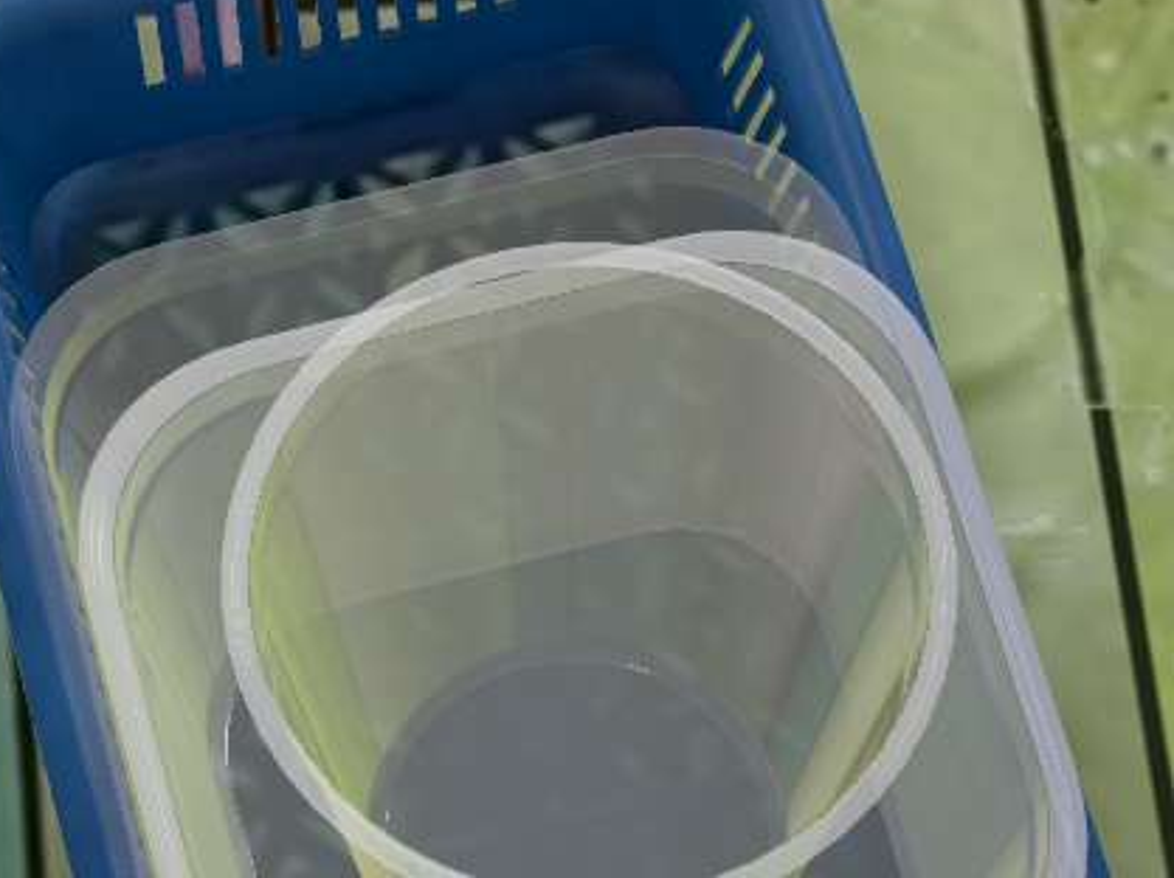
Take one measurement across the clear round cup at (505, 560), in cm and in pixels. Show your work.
True size ≈ 10.9 cm
Edges: (222, 560), (957, 560)
Size in pixels = 957 − 222 = 735 px
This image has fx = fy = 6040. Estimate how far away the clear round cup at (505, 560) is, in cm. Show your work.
Depth = focal length × true size / size in pixels = 6040 × 10.9 / 735 = 89.6 cm
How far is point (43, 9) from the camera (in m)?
1.046
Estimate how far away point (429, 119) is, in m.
1.081
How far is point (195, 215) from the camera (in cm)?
107.6
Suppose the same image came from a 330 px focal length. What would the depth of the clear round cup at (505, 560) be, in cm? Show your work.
Depth = focal length × true size / size in pixels = 330 × 10.9 / 735 = 4.9 cm
